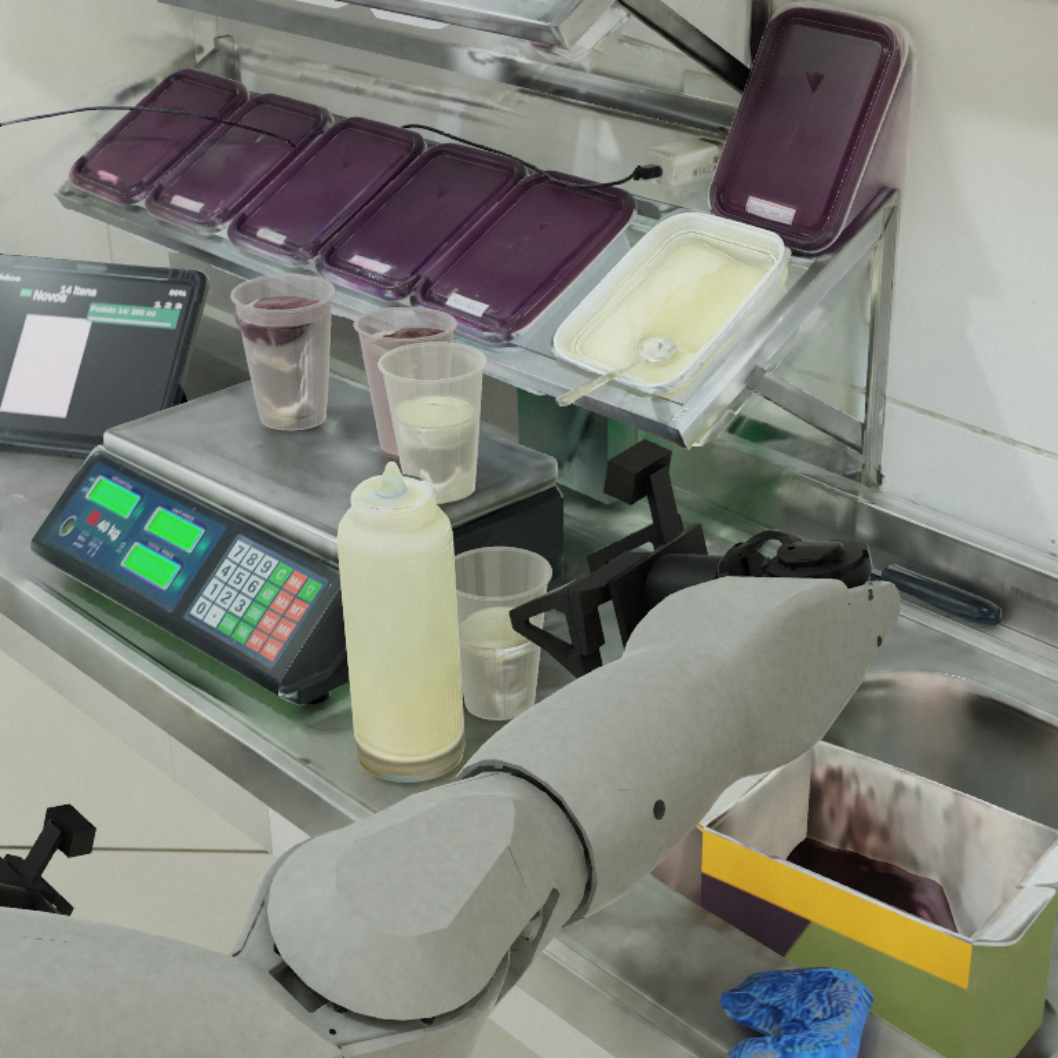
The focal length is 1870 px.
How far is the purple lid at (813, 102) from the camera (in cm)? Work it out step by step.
Physical span: about 17.3 cm
Edges: (766, 229), (848, 10)
Span in the image = sqrt((848 - 766)^2 + (229 - 10)^2) = 234 px
Distance from the camera = focal length * physical span / span in the image = 1870 * 17.3 / 234 = 138.3 cm
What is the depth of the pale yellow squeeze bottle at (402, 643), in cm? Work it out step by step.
Physical span: about 7.5 cm
Edges: (347, 647), (458, 640)
Span in the image = sqrt((458 - 347)^2 + (647 - 640)^2) = 111 px
Distance from the camera = focal length * physical span / span in the image = 1870 * 7.5 / 111 = 126.4 cm
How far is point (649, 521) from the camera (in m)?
1.648
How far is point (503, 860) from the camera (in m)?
0.848
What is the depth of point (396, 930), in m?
0.797
